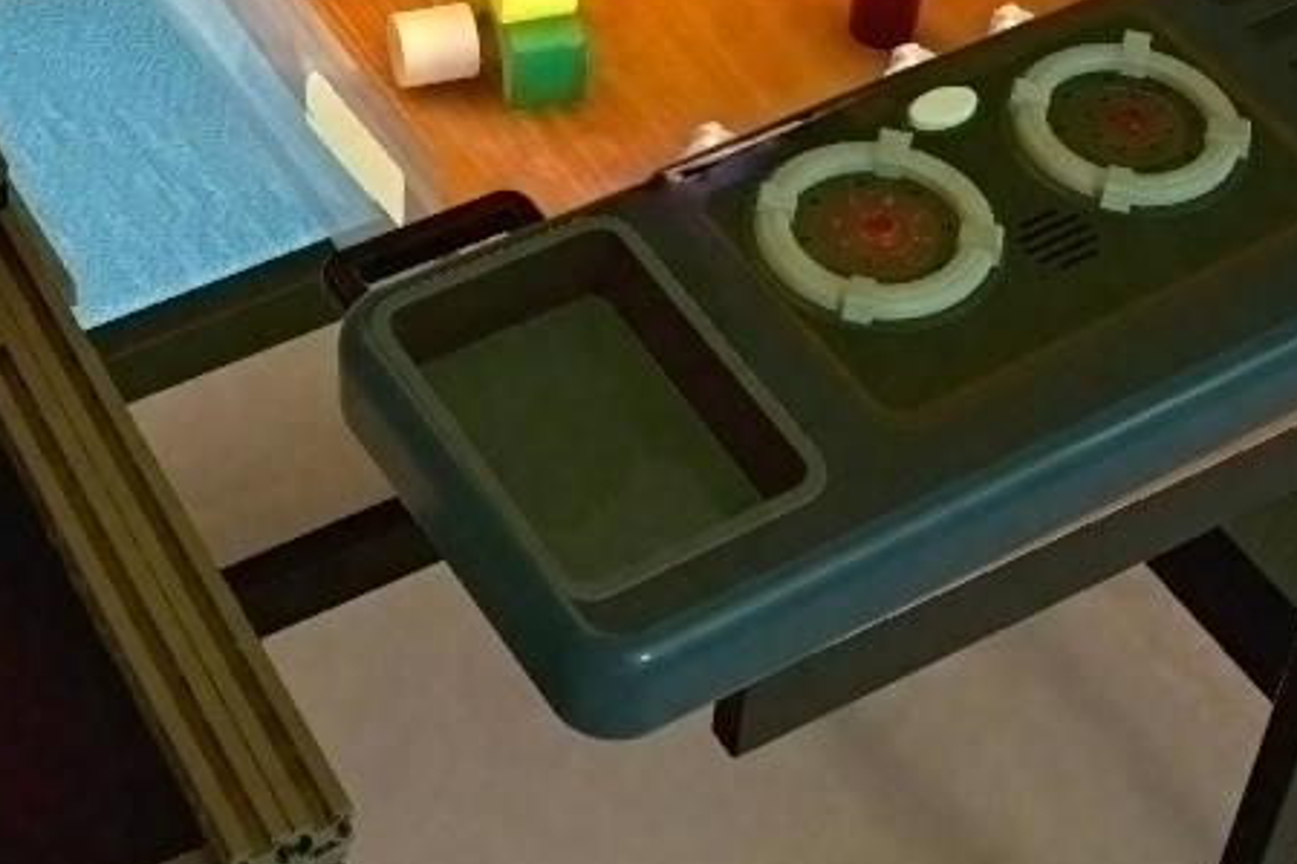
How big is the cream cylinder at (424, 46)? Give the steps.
True span ~ 3.5 cm
Opposite edges: (390, 52), (479, 37)
Apparent span = sqrt((479 - 390)**2 + (52 - 37)**2) = 90 px
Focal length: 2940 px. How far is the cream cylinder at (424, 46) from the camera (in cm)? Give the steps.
Distance = focal length * true span / apparent span = 2940 * 3.5 / 90 = 114.3 cm
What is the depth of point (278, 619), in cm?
177.4
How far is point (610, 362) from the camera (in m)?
1.018
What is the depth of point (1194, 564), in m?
1.350
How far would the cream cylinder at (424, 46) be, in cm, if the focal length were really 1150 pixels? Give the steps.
Distance = focal length * true span / apparent span = 1150 * 3.5 / 90 = 44.7 cm
